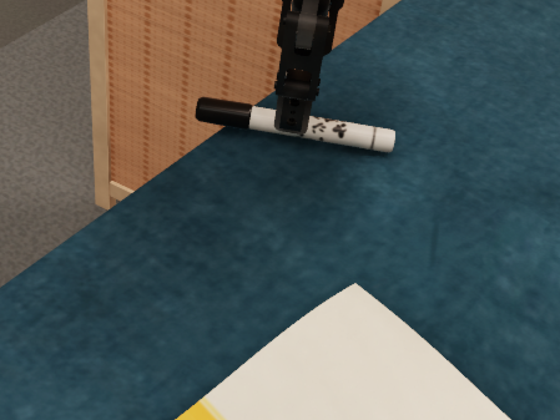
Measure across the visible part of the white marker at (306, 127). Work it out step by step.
Physical size ≈ 14.1 cm
Edge pixels: (195, 107), (394, 143)
Size in pixels = √((394 - 195)² + (143 - 107)²) = 202 px
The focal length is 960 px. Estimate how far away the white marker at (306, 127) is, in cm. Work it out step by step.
Depth = focal length · physical size / size in pixels = 960 · 14.1 / 202 = 67.0 cm
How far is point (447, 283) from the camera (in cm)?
59.4
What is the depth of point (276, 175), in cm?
65.2
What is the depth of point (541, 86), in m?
0.750
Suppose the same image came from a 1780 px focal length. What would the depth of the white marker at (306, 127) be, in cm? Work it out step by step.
Depth = focal length · physical size / size in pixels = 1780 · 14.1 / 202 = 124.2 cm
